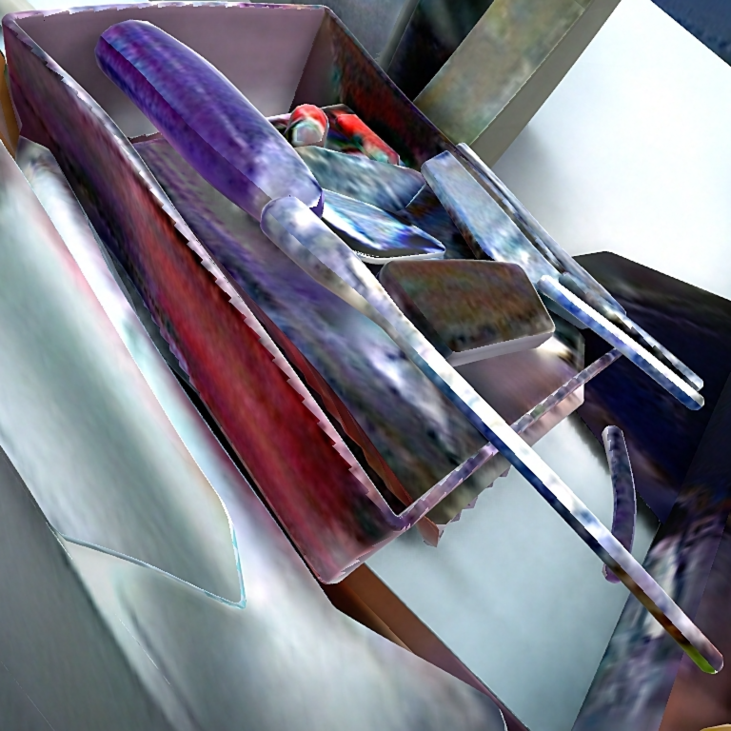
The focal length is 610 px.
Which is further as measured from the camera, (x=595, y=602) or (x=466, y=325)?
(x=595, y=602)

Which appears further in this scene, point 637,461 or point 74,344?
point 637,461

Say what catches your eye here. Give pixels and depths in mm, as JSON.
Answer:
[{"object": "purple handled screwdriver", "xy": [168, 81], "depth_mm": 140}]

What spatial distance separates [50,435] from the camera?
131mm

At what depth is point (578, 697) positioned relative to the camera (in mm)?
160

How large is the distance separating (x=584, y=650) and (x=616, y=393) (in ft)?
0.29

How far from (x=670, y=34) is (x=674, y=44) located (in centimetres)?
1.5

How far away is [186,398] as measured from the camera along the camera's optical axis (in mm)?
140

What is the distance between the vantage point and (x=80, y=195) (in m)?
0.16

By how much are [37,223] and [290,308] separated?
0.184 ft

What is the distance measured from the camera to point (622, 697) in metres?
0.14

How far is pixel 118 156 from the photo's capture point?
13.7 centimetres

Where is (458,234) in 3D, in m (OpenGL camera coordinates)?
(0.028, 0.040, -0.187)

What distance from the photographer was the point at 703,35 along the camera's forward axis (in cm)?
62.1

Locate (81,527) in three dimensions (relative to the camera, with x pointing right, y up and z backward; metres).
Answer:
(-0.061, -0.035, -0.133)

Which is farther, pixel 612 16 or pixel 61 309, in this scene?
pixel 612 16

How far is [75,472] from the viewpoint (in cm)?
13.2

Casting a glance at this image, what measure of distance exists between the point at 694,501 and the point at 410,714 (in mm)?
115
